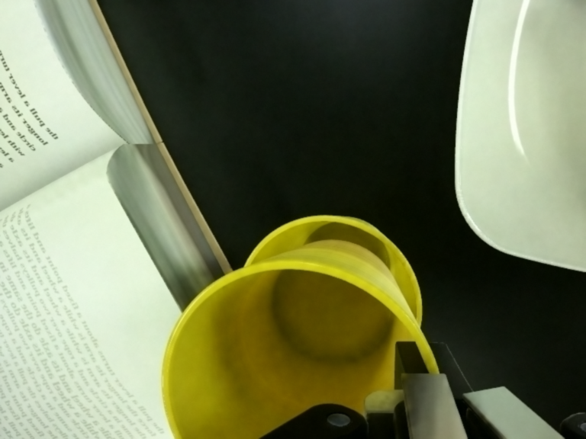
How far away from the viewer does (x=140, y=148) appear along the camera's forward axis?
0.293m

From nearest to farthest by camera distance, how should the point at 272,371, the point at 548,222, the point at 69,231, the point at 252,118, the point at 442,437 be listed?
the point at 442,437 → the point at 272,371 → the point at 69,231 → the point at 548,222 → the point at 252,118

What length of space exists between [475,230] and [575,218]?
0.051 m

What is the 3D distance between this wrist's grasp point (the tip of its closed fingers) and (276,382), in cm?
6.4

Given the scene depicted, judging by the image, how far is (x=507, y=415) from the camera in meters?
0.102

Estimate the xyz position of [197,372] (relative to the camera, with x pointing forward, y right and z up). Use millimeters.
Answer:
(171, -30, -48)

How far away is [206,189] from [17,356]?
0.130m

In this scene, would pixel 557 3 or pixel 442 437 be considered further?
pixel 557 3

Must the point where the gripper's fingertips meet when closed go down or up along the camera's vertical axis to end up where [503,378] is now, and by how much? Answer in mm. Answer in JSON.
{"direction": "down", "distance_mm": 42}

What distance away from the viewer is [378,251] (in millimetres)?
300

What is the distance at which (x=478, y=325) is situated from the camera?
30.1 centimetres

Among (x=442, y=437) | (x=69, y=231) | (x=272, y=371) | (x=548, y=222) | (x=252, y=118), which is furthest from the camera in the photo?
(x=252, y=118)

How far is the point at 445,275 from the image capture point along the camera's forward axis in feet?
0.983

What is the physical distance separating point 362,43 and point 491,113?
0.249 feet

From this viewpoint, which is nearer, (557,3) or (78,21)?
(557,3)

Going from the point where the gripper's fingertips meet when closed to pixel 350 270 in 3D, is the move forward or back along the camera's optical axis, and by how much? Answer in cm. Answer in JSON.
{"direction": "back", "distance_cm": 2.1}

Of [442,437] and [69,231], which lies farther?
[69,231]

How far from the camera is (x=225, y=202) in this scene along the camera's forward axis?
1.038ft

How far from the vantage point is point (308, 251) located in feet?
0.553

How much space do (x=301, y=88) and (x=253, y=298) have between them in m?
0.138

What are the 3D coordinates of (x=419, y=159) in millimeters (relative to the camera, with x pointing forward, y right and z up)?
(293, 68, 32)

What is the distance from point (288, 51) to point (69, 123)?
0.392 ft

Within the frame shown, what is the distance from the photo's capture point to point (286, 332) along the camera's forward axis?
0.231 m

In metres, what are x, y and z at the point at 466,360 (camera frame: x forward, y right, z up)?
(0.305, 0.097, -0.079)

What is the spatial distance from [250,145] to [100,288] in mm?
112

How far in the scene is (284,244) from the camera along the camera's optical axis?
0.264m

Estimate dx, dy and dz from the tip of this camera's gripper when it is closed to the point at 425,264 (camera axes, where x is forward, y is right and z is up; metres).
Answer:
(0.137, 0.035, 0.021)
